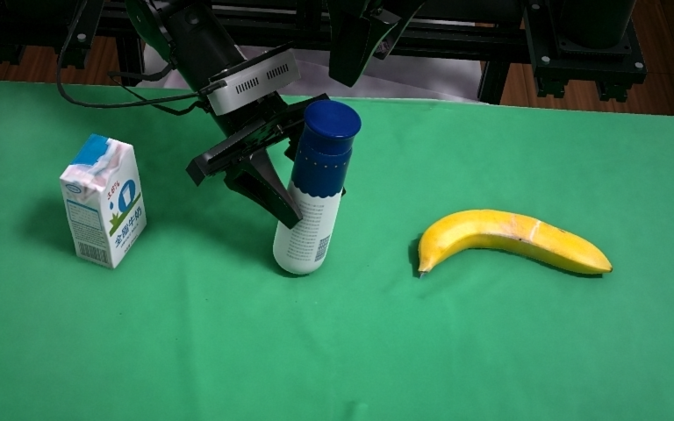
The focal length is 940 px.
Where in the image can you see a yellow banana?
(485,231)

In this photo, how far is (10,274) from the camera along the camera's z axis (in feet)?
2.822

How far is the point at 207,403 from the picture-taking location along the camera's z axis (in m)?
0.786

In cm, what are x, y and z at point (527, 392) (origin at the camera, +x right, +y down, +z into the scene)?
(16.5, 15.8, 81.5)

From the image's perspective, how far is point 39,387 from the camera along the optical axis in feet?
2.584

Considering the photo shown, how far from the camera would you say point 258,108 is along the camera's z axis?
814mm

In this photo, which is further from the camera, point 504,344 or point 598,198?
point 598,198

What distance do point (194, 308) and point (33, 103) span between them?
32.5 centimetres

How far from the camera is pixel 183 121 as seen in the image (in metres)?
1.005

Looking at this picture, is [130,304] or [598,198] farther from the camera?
[598,198]

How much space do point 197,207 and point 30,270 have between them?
16.8 centimetres

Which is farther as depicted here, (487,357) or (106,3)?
(106,3)

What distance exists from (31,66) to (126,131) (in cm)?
128.6

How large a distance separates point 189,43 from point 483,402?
0.404 meters

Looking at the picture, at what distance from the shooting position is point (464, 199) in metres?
0.958

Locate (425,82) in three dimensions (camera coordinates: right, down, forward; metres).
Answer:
(0.132, -0.191, 1.410)

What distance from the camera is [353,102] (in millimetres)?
1043

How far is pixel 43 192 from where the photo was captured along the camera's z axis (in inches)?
36.51
